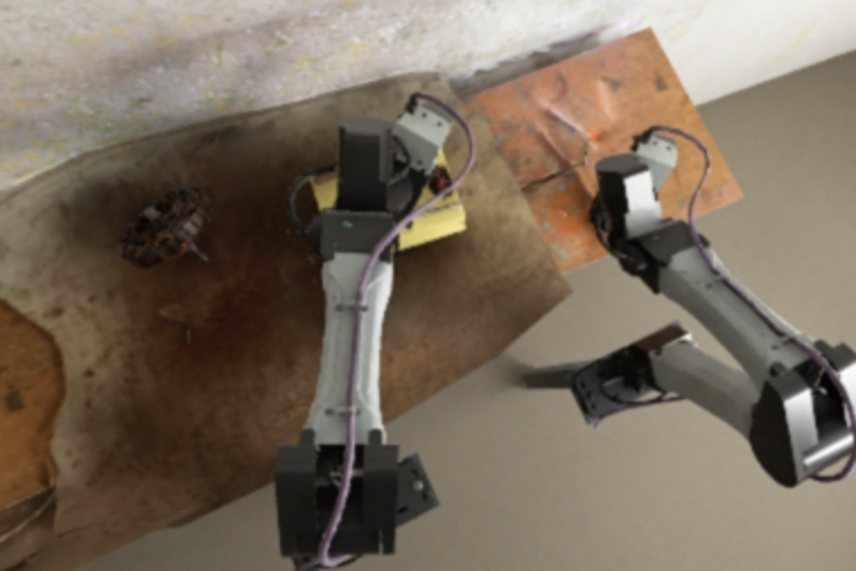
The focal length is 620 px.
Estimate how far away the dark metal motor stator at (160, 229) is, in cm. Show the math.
Actual span ≈ 11.4 cm
Edges: (126, 233), (207, 224)
Span in pixels = sqrt((207 - 126)^2 + (233 - 224)^2) = 81 px
Depth = focal length * actual span / span in pixels = 620 * 11.4 / 81 = 87.3 cm
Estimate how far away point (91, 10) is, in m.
0.627
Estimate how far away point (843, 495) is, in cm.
174.7
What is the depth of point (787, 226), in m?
1.909
